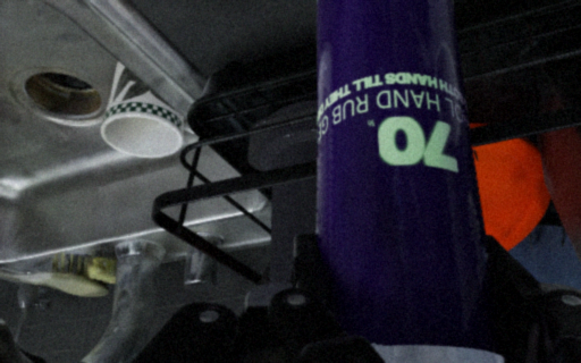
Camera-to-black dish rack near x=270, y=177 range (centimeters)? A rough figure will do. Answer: 29
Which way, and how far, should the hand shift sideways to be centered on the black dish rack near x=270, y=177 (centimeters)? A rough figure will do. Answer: left: 4
